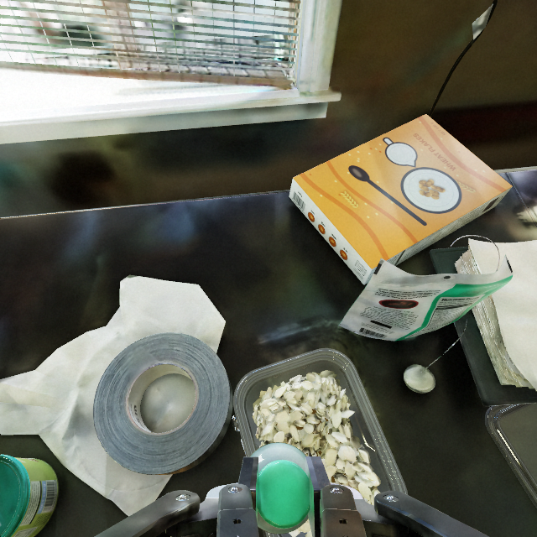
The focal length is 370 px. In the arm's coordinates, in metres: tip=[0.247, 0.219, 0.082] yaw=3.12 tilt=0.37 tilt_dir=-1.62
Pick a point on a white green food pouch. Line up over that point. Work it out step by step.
White green food pouch: pixel (377, 307)
Going straight down, the gripper lands at: (280, 478)
Error right in the image ≈ 0.116 m
Error up in the image ≈ 0.166 m
Image right, in the arm's axes = (cos(yaw), sin(yaw)) = (cos(3.12), sin(3.12)) = (-1.000, 0.022)
Image up, in the arm's axes = (-sin(yaw), cos(yaw)) = (-0.022, -1.000)
Move = error right × image right + error up × image up = 0.116 × (-1.000, 0.022) + 0.166 × (-0.022, -1.000) = (-0.120, -0.163) m
New position = tip + move = (0.247, 0.219) + (-0.120, -0.163) = (0.127, 0.056) m
Length of the move = √((-0.120)² + (-0.163)²) = 0.202 m
Lined up before moving (within 0.02 m)? 0.202 ≥ 0.02, so no
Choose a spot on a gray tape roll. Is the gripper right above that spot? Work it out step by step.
Gray tape roll: pixel (134, 441)
Going straight down, the gripper lands at: (280, 478)
Error right in the image ≈ -0.149 m
Error up in the image ≈ 0.034 m
Image right, in the arm's axes = (cos(yaw), sin(yaw)) = (cos(3.12), sin(3.12)) = (-1.000, 0.022)
Image up, in the arm's axes = (-sin(yaw), cos(yaw)) = (-0.022, -1.000)
Move = error right × image right + error up × image up = -0.149 × (-1.000, 0.022) + 0.034 × (-0.022, -1.000) = (0.148, -0.037) m
New position = tip + move = (0.247, 0.219) + (0.148, -0.037) = (0.395, 0.182) m
Length of the move = √(0.148² + (-0.037)²) = 0.153 m
Lined up (within 0.02 m)? 0.153 ≥ 0.02, so no
